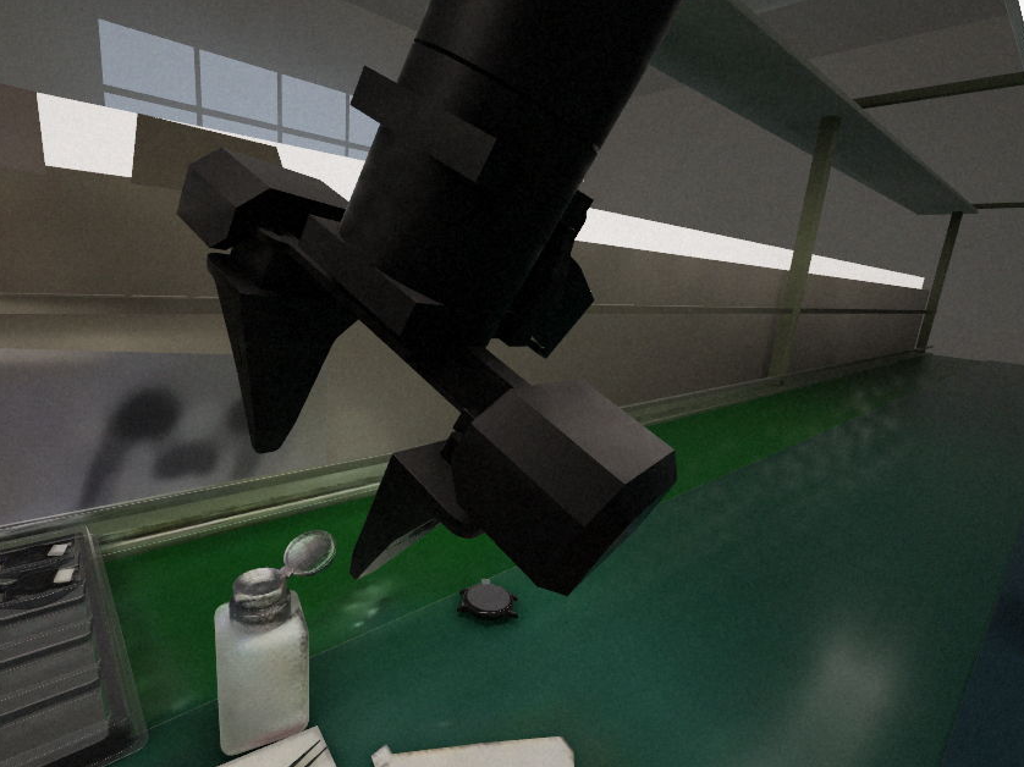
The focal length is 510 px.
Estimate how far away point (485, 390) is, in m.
0.145
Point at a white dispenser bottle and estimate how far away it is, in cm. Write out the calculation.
Pixel: (275, 689)
Edges: (217, 674), (308, 670)
Apparent size = sqrt((308 - 217)**2 + (674 - 670)**2) = 91 px
Physical size ~ 5.3 cm
Depth = focal length * physical size / apparent size = 510 * 5.3 / 91 = 29.7 cm
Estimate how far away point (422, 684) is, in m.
0.378
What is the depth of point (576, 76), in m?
0.115
